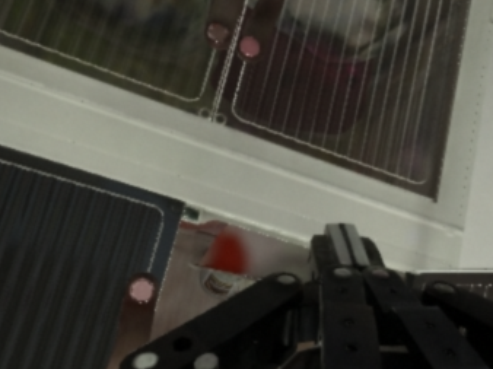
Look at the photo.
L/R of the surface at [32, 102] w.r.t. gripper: Left
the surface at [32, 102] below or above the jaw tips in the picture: Above
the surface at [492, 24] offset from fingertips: Right: 18 centimeters / up: 9 centimeters / forward: 27 centimeters
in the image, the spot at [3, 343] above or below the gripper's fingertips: Below
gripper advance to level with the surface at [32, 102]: 11 centimeters
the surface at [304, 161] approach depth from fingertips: 15 centimeters
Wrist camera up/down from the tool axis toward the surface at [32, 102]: Up
